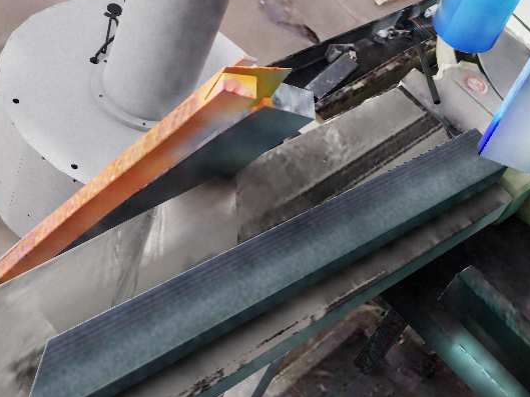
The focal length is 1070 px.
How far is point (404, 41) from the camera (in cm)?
132.4
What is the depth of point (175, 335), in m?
0.775
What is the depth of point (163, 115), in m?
1.827
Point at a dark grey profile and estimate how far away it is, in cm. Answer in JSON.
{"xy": [190, 305], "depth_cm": 79.7}
